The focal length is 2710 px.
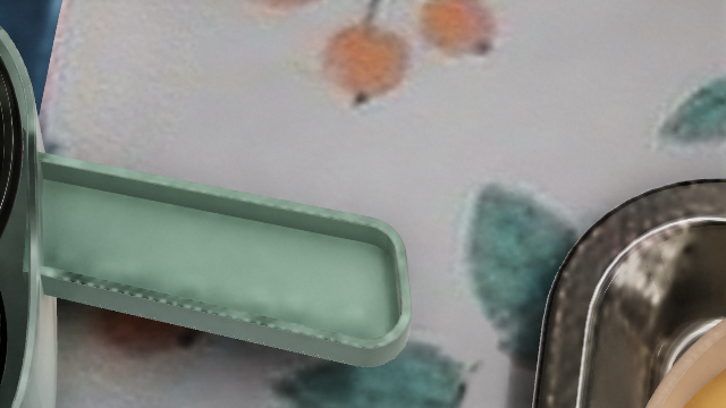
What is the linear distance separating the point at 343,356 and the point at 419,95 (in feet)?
0.292

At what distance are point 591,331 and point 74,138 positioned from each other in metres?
0.127

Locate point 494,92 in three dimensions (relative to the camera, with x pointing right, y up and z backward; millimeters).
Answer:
(30, 26, -622)

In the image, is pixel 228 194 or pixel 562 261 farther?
pixel 562 261

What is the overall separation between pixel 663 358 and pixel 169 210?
0.113 metres

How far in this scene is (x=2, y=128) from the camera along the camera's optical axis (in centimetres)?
50.3

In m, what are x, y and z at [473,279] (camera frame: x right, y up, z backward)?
(0.024, -0.017, -0.600)

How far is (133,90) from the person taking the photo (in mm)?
619

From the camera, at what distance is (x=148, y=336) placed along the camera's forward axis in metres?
0.592

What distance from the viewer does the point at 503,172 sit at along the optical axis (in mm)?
612

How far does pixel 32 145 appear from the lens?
22.18 inches

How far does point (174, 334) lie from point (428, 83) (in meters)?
0.085

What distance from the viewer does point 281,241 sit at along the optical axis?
56.7 centimetres

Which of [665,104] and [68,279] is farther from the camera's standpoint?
[665,104]

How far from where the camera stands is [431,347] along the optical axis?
23.34 inches

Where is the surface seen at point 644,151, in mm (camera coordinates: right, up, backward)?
(64, 12, -616)

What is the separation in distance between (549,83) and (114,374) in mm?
122

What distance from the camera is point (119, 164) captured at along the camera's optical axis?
0.611 meters

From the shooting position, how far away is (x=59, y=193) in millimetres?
570

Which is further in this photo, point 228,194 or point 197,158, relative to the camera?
point 197,158

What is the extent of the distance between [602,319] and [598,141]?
0.183 ft
